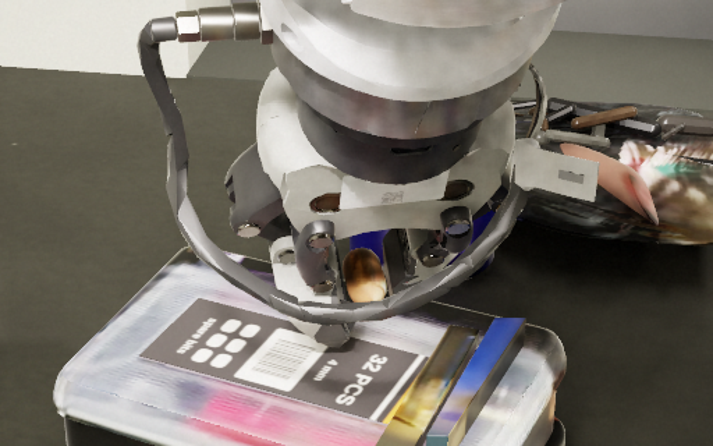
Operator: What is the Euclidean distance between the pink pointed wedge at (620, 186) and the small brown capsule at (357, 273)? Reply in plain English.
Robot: Going straight from the pink pointed wedge at (620, 186) to the small brown capsule at (357, 273) covers 0.209 metres.
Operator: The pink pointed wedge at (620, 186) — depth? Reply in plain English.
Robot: The range from the camera to the pink pointed wedge at (620, 186) is 0.722 metres.
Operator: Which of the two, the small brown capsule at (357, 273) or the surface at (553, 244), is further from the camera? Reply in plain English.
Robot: Comparing the surface at (553, 244) and the small brown capsule at (357, 273), the more distant object is the surface at (553, 244).
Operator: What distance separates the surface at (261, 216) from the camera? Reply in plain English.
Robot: The surface at (261, 216) sits 0.484 metres from the camera.
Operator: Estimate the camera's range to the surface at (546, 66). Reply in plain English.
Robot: By my estimate, the surface at (546, 66) is 2.248 metres from the camera.
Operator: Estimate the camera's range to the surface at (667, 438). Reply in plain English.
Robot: The z-distance from the camera to the surface at (667, 438) is 0.589 metres.
